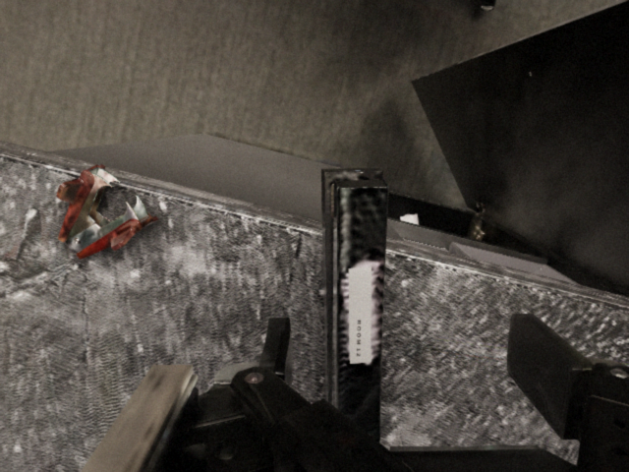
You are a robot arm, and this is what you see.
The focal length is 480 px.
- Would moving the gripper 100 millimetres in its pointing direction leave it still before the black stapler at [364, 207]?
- No.
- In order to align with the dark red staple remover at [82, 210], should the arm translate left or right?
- Hmm, left.
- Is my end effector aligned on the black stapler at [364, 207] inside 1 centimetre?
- No.
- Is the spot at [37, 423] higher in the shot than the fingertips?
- No.
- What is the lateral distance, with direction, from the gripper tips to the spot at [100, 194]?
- Something like 5.9 inches to the left.
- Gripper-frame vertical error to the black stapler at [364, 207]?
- You'd move 1.2 inches up.
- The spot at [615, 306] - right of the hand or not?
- Yes.
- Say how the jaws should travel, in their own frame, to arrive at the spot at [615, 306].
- The hand-frame displacement from the fingertips to the spot at [615, 306] is 6.8 inches to the right, 1.8 inches down and 5.5 inches forward.
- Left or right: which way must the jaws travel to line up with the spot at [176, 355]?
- The answer is left.
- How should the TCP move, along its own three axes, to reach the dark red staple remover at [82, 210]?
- It's 6.3 inches to the left, 0.9 inches up and 4.6 inches forward in the gripper's frame.
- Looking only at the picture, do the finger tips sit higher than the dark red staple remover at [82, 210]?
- No.
